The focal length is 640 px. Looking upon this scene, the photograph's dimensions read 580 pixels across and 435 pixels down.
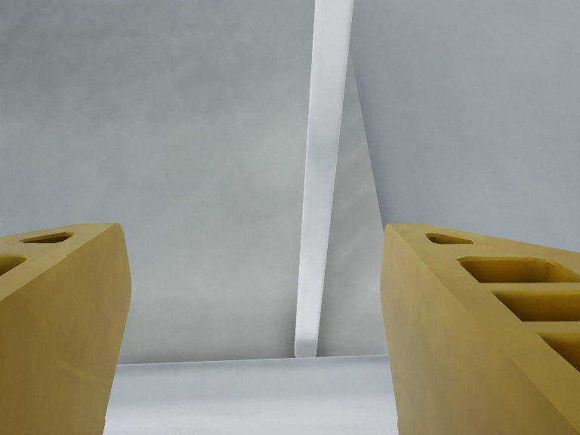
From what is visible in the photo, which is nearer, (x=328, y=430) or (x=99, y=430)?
(x=99, y=430)

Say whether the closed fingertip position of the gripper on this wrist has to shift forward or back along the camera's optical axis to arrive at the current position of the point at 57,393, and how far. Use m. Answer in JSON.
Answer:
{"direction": "back", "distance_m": 0.025}

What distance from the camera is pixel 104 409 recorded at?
0.092m

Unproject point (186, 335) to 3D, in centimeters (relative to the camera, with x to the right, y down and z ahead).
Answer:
(-3.5, 4.0, 21.6)

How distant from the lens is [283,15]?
0.366 meters

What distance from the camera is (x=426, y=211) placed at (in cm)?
29.7

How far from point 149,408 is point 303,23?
0.248m

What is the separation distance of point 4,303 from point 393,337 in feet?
0.177

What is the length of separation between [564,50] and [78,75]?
282 millimetres

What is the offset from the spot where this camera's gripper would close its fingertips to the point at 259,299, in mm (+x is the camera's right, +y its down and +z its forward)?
(-5, 24, 128)

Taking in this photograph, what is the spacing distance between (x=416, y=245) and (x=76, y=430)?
4.9cm

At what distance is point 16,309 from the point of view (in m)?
0.063

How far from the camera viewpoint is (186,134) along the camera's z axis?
0.953ft

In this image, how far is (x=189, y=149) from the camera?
0.930 feet

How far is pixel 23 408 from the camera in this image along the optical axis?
2.57 inches

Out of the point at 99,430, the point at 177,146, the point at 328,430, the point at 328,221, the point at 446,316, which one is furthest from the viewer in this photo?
the point at 177,146

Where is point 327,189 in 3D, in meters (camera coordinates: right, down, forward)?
(0.009, -0.007, 0.155)

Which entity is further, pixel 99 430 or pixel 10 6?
pixel 10 6

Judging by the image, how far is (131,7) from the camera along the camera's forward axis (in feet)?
1.215

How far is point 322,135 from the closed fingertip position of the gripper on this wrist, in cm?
5.1

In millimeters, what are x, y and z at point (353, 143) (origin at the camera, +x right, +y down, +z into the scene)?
(28, -33, 288)

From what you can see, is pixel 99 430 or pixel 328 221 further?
pixel 328 221

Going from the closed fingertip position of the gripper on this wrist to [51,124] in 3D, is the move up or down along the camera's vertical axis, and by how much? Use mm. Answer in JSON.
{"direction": "up", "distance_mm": 49}

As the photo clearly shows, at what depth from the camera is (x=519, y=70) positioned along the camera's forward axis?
37.2 centimetres

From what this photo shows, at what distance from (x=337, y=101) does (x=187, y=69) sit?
20.7 cm

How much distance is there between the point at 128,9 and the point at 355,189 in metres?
0.191

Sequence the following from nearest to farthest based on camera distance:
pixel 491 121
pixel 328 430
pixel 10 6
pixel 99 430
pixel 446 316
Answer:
pixel 446 316 → pixel 99 430 → pixel 328 430 → pixel 491 121 → pixel 10 6
